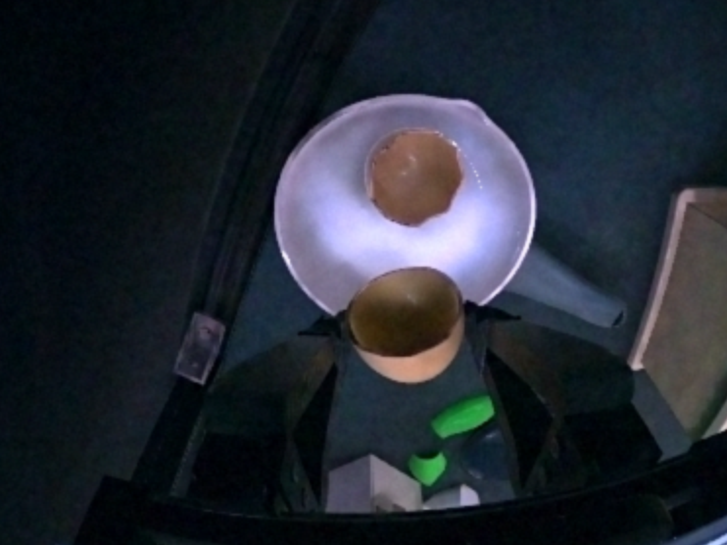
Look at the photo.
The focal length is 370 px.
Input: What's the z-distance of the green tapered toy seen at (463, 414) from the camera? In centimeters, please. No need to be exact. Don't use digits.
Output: twenty-six centimetres
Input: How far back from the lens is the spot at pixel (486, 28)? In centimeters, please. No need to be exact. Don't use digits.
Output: fourteen centimetres
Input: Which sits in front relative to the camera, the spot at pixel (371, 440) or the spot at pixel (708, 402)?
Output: the spot at pixel (708, 402)
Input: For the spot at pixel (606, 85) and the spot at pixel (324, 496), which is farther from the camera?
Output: the spot at pixel (606, 85)
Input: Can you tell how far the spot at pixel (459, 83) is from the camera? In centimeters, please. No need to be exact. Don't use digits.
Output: sixteen centimetres
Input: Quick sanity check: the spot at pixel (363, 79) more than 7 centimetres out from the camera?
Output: yes
